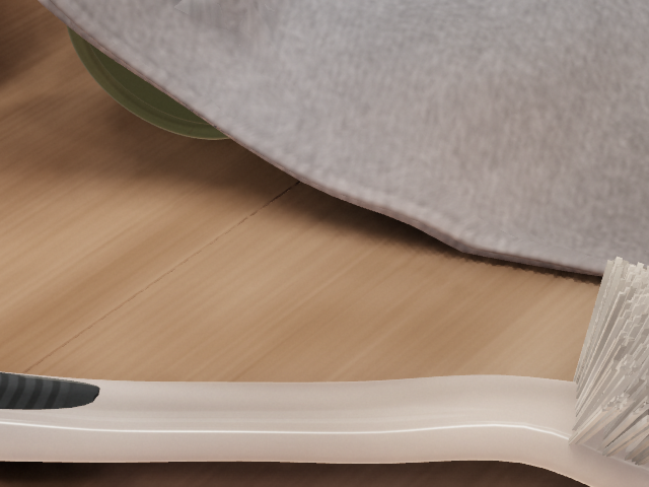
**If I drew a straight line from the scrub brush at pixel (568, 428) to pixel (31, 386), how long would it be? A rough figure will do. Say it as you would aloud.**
ten centimetres

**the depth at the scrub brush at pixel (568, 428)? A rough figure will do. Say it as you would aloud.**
thirty-eight centimetres

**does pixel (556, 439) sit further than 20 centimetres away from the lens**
yes

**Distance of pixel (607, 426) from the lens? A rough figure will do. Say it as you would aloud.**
thirty-eight centimetres

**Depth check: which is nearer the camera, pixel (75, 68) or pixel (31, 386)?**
pixel (31, 386)

